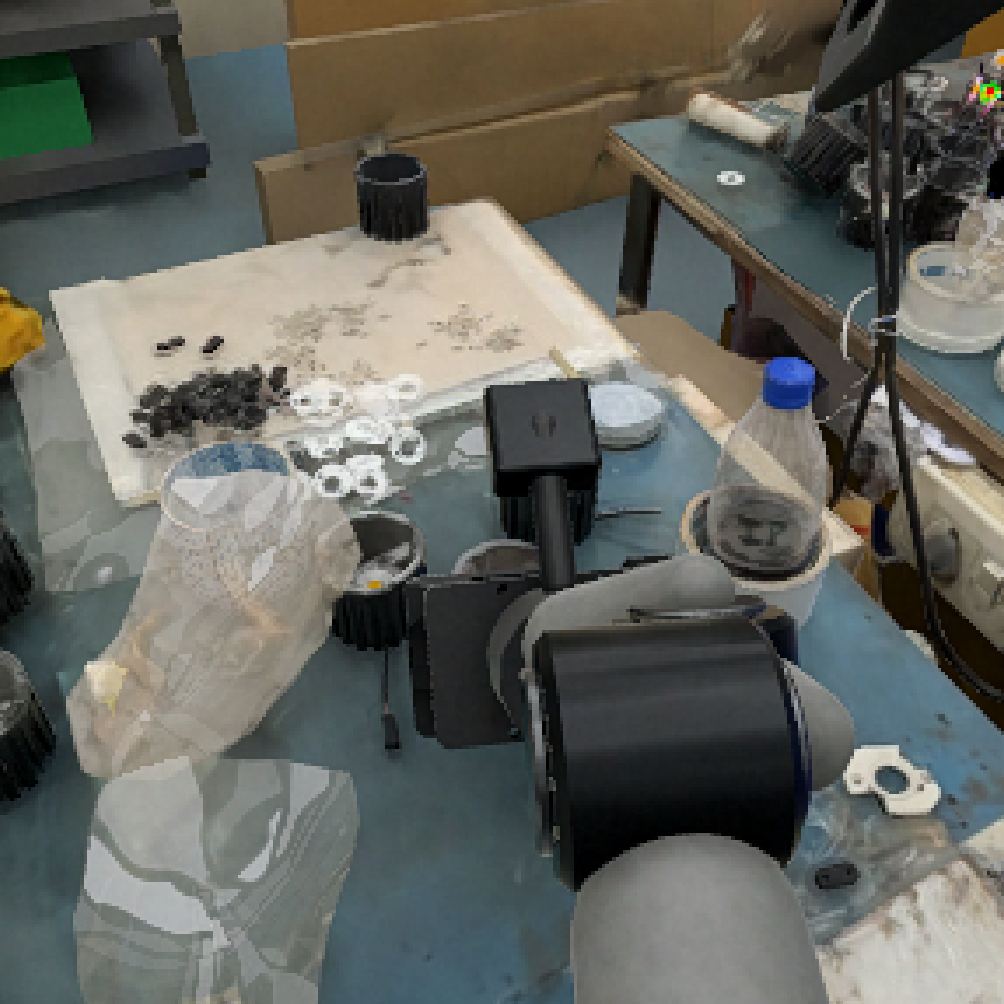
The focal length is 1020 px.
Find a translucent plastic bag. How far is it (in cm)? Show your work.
Location: (246, 631)
Endpoints: (133, 597), (296, 677)
Size in the image = sqrt((296 - 133)**2 + (677 - 597)**2) = 182 px
True size ~ 9.0 cm
Distance = focal length * true size / size in the image = 1020 * 9.0 / 182 = 50.4 cm
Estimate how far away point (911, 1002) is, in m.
0.44
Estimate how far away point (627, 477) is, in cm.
68.5
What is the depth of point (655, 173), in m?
1.03
